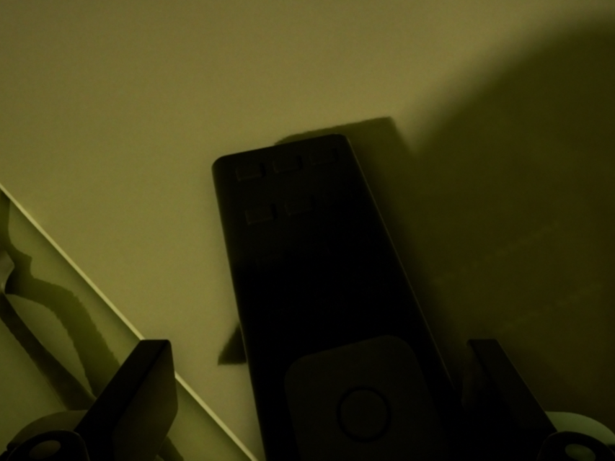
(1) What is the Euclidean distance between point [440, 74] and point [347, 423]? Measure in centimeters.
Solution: They're about 16.8 centimeters apart.
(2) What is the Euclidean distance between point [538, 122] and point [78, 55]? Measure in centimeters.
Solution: They're about 21.0 centimeters apart.
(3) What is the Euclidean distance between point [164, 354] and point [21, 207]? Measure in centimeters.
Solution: They're about 10.5 centimeters apart.
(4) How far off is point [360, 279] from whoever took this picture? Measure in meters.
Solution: It's 0.143 meters away.
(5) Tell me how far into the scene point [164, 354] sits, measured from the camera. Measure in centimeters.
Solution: I'd estimate 12.3 centimeters.
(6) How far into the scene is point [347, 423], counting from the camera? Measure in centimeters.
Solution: Roughly 11.9 centimeters from the viewpoint.
